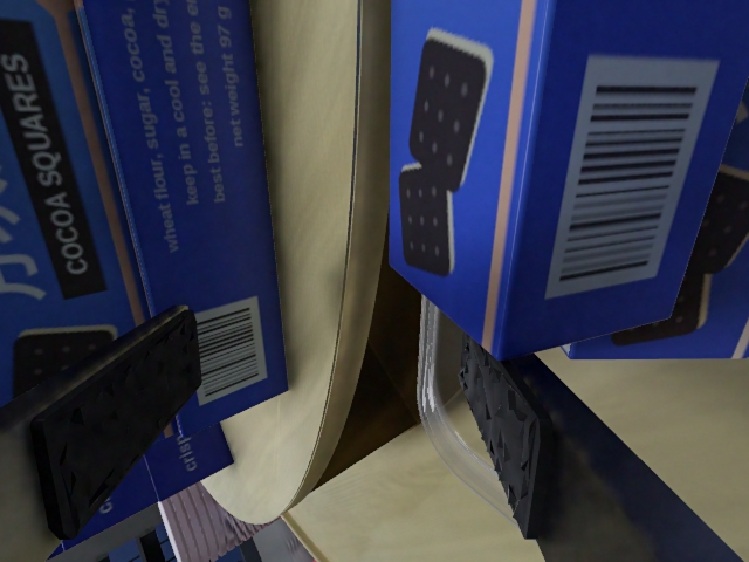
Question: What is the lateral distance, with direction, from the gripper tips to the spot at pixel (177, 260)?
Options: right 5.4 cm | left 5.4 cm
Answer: left 5.4 cm

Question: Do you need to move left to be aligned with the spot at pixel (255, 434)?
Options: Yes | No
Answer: Yes

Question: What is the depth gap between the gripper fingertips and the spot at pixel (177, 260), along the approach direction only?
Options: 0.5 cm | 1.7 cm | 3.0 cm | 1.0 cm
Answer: 3.0 cm

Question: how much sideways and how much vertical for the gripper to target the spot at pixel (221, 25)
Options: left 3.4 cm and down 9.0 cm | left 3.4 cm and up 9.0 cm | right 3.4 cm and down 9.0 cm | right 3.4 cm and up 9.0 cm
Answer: left 3.4 cm and up 9.0 cm

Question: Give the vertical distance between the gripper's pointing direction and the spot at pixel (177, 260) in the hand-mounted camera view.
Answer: up 1.8 cm

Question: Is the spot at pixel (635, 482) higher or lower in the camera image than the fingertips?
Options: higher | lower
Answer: lower

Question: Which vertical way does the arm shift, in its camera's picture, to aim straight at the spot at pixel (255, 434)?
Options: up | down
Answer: down

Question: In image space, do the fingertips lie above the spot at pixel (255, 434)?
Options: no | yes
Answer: yes

